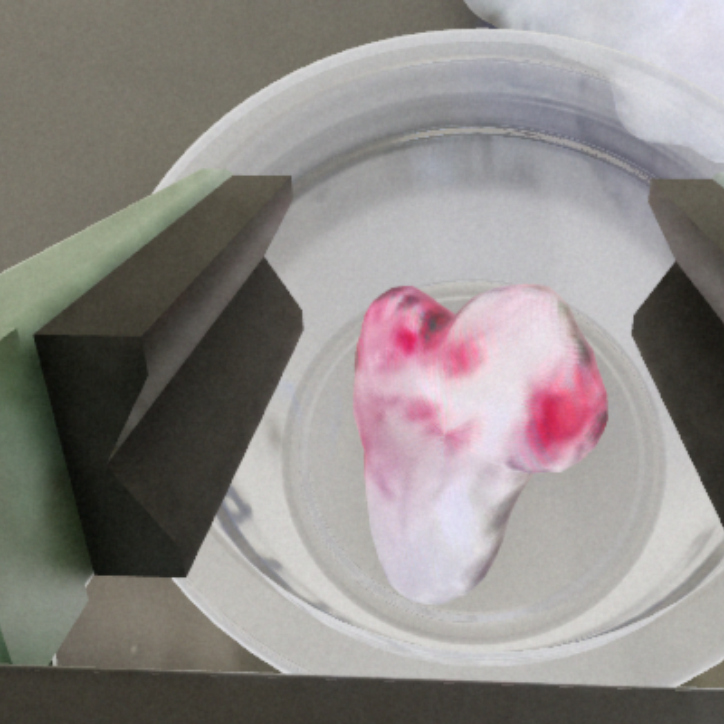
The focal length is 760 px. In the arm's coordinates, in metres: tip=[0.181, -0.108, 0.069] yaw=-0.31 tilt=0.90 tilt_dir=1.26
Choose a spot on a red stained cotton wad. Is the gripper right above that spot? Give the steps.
Red stained cotton wad: pixel (529, 404)
Going straight down, the gripper lands at: (464, 363)
Gap right in the picture ≈ 0.012 m
Gap up in the picture ≈ -0.007 m
Picture right, in the arm's axes = (cos(yaw), sin(yaw)) = (cos(-0.31), sin(-0.31)) = (0.952, -0.305)
Picture up, in the arm's axes = (-sin(yaw), cos(yaw)) = (0.305, 0.952)
Move = gap right × picture right + gap up × picture up = 0.012 × (0.952, -0.305) + (-0.007) × (0.305, 0.952) = (0.009, -0.010) m
Target = tip + move = (0.181, -0.108) + (0.009, -0.010) = (0.190, -0.118) m
Distance to move = √(0.009² + (-0.010)²) = 0.013 m
Lined up (within 0.02 m)? 0.013 < 0.02, so yes
